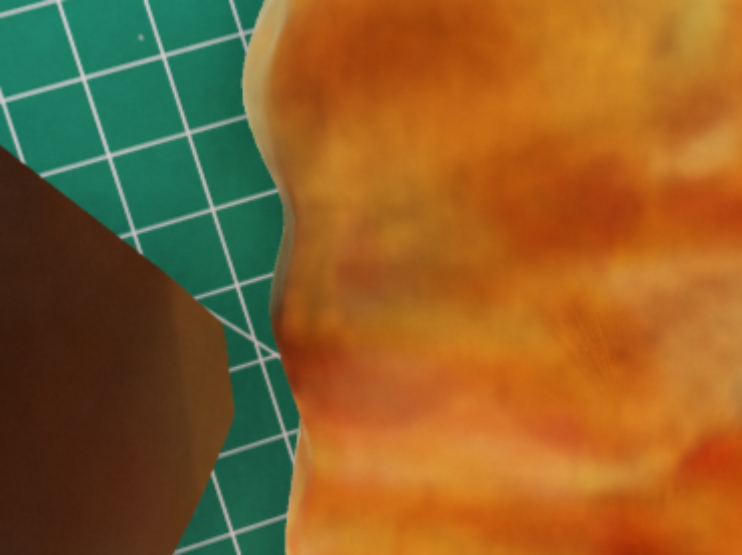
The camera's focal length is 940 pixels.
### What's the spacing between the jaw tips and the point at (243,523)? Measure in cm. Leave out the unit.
5.0

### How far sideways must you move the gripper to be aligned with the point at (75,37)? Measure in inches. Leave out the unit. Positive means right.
-2.3

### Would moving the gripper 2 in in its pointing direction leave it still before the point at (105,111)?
No.

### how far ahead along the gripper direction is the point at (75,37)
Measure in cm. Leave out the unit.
3.1

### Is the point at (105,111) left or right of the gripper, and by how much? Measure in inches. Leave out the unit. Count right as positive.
-2.2

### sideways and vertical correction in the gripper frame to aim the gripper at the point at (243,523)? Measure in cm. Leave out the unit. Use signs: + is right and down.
-3.9, 2.9

